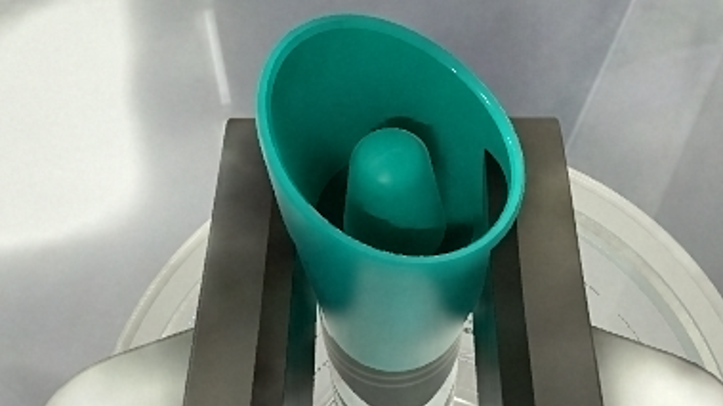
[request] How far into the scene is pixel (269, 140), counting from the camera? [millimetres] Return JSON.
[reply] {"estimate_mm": 84}
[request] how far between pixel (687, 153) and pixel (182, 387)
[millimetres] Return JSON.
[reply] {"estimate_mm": 209}
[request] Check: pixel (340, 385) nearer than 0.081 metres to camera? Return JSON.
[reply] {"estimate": false}
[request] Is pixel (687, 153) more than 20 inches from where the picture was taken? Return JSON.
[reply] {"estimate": false}
